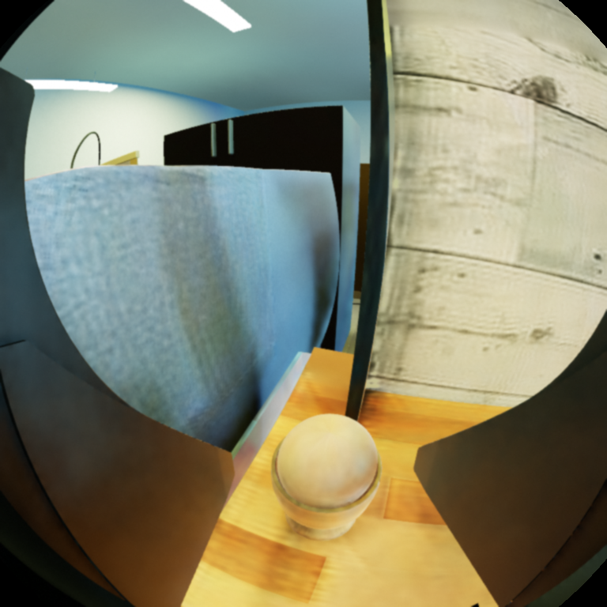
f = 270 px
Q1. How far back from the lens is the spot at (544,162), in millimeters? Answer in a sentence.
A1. The distance between the lens and the spot at (544,162) is 103 millimeters.

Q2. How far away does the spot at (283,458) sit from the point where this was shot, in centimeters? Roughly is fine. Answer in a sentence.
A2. The spot at (283,458) is at a depth of 9 centimeters.

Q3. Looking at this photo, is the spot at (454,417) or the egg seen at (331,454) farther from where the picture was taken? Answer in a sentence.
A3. Between the spot at (454,417) and the egg seen at (331,454), the object deeper in the scene is the spot at (454,417).

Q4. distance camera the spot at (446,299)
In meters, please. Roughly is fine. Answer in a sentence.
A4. Along the camera's viewing axis, the spot at (446,299) is 0.16 meters out.

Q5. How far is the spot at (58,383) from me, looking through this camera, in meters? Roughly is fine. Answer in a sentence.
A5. Looking through the camera, the spot at (58,383) is about 0.02 meters away.

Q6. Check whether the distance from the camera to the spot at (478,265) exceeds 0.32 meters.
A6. No

